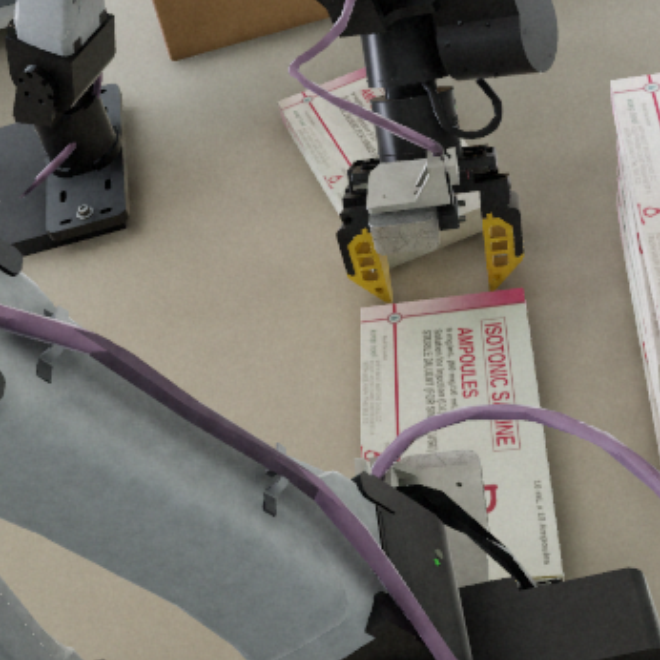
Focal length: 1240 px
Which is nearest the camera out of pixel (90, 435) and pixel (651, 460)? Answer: Pixel (90, 435)
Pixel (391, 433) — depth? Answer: 0.791 metres
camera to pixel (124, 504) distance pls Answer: 0.386 metres
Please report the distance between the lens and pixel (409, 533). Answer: 0.476 metres
